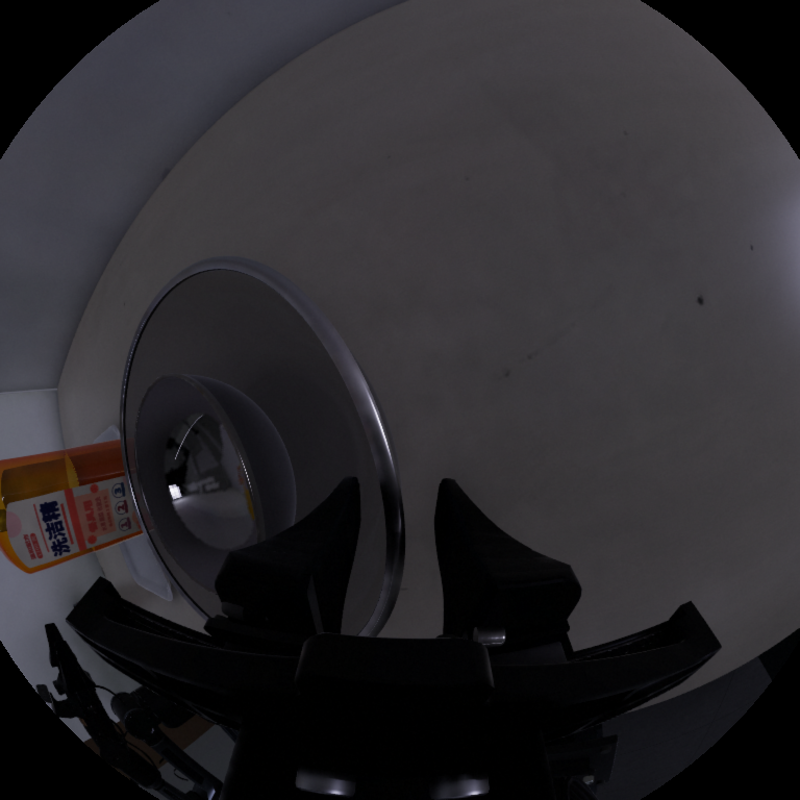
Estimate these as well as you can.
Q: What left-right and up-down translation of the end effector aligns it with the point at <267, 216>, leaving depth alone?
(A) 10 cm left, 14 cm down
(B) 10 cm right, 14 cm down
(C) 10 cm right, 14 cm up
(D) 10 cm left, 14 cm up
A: D
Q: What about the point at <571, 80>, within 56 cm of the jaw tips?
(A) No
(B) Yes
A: B
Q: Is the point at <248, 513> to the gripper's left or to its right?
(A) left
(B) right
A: A
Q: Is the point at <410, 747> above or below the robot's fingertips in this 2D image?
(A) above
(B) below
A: B
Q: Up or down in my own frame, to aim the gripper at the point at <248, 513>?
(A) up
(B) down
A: B
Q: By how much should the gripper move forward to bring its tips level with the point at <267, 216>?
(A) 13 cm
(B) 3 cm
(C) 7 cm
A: A
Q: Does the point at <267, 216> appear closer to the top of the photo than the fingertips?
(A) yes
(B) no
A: A
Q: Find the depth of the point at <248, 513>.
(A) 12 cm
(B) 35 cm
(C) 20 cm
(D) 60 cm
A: C
